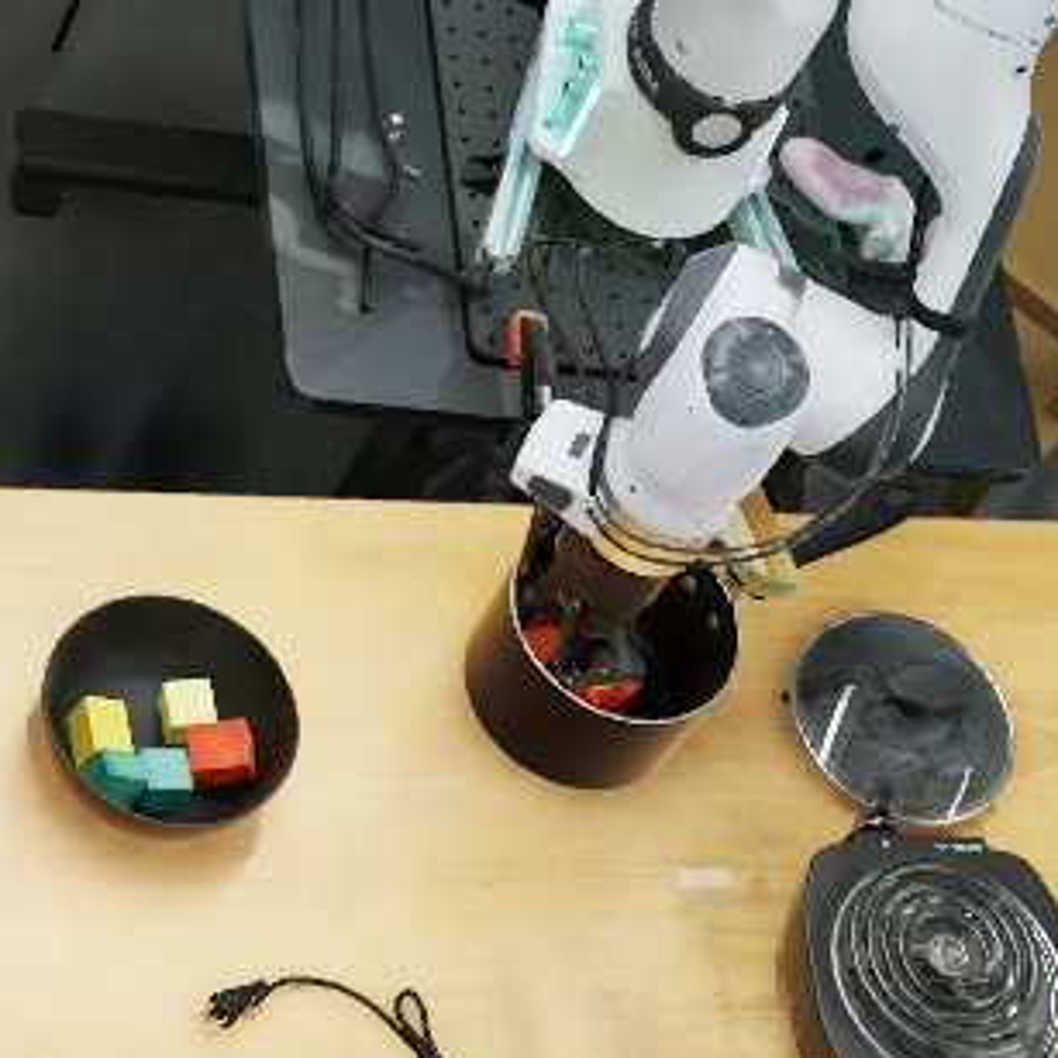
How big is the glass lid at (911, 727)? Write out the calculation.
Actual span: about 17.0 cm
Opposite edges: (815, 630), (988, 804)
Apparent span = sqrt((988 - 815)^2 + (804 - 630)^2) = 245 px
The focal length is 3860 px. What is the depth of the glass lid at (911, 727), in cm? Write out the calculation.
Distance from the camera = focal length * actual span / apparent span = 3860 * 17.0 / 245 = 267.8 cm
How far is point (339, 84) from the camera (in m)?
2.836
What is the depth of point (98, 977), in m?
2.433
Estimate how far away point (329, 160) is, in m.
2.809
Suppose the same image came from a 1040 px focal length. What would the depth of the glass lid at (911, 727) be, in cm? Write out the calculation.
Distance from the camera = focal length * actual span / apparent span = 1040 * 17.0 / 245 = 72.2 cm
